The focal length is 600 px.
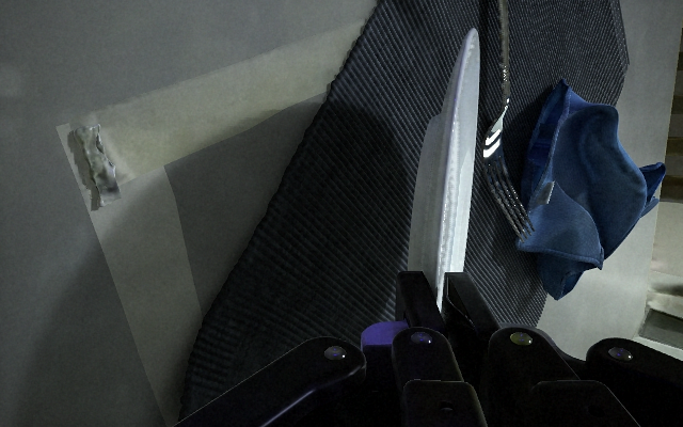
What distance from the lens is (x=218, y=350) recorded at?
0.204 metres

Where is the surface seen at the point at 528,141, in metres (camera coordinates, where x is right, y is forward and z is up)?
(0.124, 0.395, 0.048)

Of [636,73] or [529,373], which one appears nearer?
[529,373]

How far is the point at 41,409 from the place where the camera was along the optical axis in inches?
6.36

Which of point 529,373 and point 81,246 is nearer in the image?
point 529,373

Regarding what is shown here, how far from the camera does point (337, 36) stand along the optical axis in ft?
0.749

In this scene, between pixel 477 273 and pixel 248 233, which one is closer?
pixel 248 233

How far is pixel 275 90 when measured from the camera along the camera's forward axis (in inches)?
8.19

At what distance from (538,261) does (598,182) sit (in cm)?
7.2

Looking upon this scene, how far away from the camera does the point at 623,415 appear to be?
3.61 inches

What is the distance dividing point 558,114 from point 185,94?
300mm

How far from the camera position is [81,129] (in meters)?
0.153

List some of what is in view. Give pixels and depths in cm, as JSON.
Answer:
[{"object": "fork", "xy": [494, 140], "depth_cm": 34.7}, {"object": "white plate", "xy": [447, 210], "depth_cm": 22.6}, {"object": "blue cloth napkin", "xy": [567, 202], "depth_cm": 37.7}]

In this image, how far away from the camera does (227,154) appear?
0.644ft

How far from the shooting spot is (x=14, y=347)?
15.3cm

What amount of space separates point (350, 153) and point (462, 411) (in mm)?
164

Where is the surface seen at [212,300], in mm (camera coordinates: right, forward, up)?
(-44, 204, -30)
